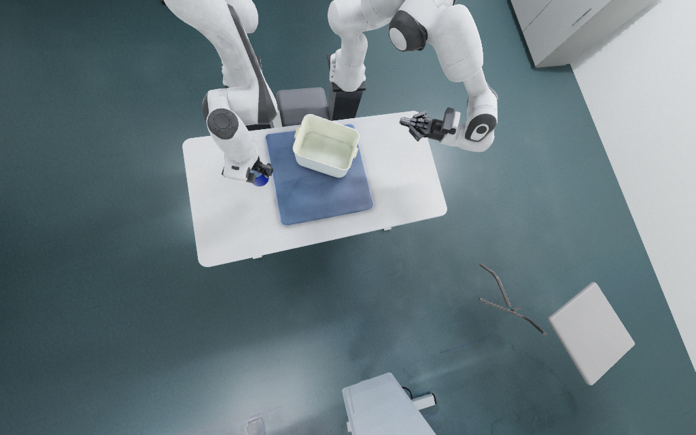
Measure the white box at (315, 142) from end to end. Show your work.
Physical size ≈ 26.8 cm
Edge pixels: (294, 135), (356, 156)
Size in the image = √((356 - 294)² + (156 - 135)²) = 65 px
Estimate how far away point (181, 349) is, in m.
1.551
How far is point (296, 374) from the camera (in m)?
1.625
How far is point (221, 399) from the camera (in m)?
1.534
